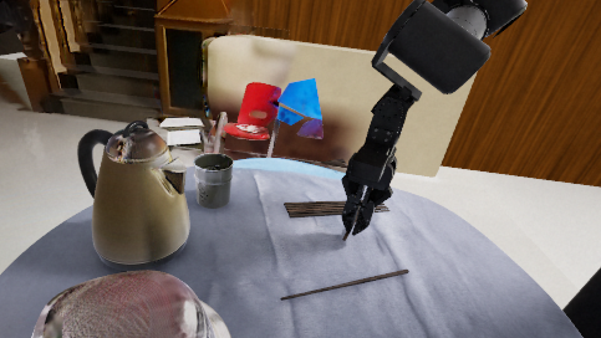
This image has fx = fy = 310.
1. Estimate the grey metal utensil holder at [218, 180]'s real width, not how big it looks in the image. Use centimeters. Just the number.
7.6
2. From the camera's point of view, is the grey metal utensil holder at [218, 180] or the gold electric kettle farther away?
grey metal utensil holder
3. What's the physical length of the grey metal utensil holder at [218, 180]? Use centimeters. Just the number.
12.8
